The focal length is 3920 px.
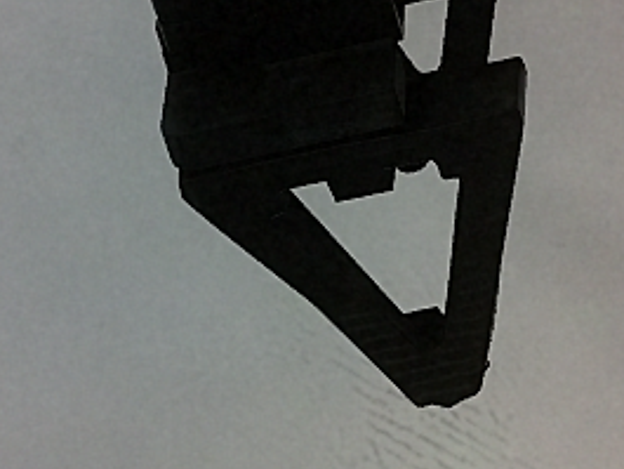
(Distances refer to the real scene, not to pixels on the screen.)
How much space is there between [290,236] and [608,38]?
26.8 centimetres

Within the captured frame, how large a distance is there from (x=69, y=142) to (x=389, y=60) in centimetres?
26.1

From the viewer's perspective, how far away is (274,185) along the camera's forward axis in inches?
29.17

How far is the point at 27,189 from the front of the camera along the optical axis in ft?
3.215

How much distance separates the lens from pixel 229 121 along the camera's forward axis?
0.734 metres

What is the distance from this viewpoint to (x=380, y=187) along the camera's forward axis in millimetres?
743

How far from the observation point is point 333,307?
771 mm

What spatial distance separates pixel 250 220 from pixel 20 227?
9.23 inches

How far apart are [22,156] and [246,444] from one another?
0.097 meters

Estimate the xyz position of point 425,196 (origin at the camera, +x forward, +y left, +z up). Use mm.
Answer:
(982, -28, 9)

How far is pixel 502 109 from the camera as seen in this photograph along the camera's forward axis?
0.730 metres

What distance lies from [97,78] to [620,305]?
5.70 inches

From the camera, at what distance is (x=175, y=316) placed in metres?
0.965

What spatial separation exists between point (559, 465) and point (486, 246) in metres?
0.199

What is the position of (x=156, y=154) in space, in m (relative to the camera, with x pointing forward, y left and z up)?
(0.986, 0.039, 0.020)

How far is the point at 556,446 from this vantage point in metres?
0.951

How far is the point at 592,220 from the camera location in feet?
3.215

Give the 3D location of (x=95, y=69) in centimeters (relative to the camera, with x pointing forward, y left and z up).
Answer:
(99.6, 5.5, 4.2)
